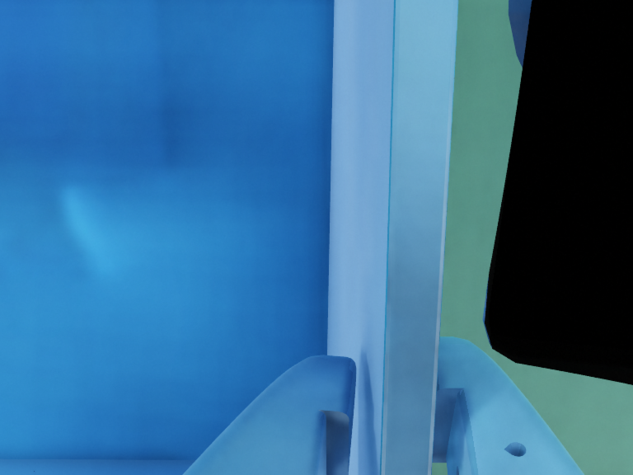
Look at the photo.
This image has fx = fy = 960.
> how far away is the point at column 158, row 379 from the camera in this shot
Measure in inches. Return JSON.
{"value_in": 6.3}
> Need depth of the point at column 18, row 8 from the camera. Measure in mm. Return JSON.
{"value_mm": 135}
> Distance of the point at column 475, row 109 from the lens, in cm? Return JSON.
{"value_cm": 16.4}
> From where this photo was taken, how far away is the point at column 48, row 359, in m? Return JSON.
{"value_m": 0.159}
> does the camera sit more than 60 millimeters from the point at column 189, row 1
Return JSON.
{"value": true}
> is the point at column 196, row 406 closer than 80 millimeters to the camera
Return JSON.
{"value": false}
